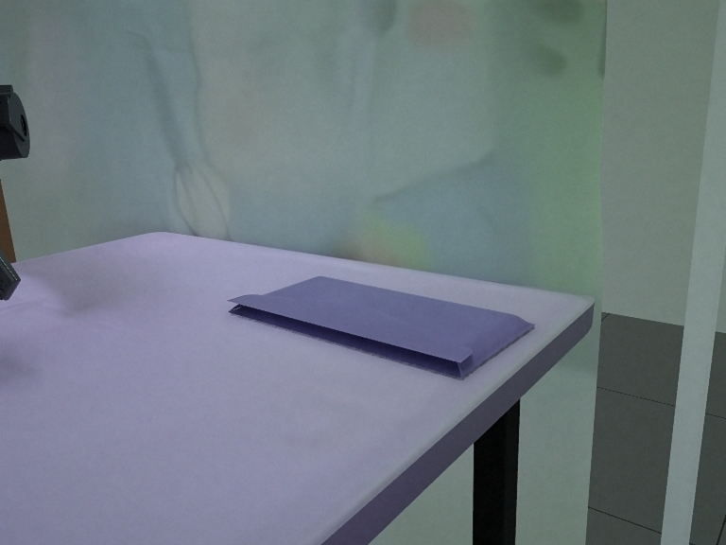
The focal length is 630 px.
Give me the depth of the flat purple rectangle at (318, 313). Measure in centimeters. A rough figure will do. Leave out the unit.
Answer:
48
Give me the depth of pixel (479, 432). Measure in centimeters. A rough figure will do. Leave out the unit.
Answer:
36
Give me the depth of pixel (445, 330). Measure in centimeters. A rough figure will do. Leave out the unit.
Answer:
44
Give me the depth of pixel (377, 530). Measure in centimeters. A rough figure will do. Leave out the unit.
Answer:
28
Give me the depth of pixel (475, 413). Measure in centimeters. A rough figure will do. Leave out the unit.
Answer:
35
